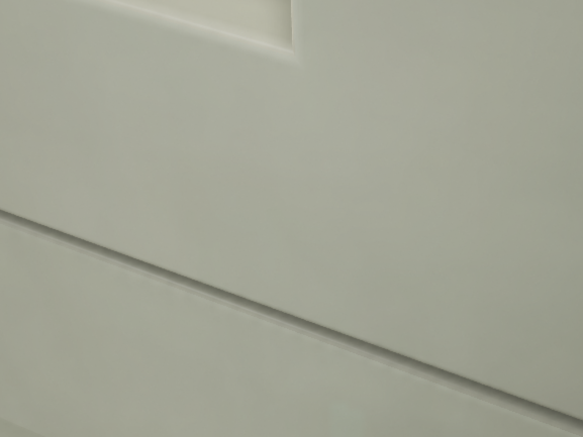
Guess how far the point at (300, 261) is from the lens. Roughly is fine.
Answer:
It's about 10 cm away.
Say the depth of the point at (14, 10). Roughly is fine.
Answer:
Roughly 9 cm.
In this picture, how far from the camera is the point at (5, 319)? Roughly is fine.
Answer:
Estimated at 14 cm.
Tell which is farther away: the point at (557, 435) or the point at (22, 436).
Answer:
The farther one is the point at (22, 436).
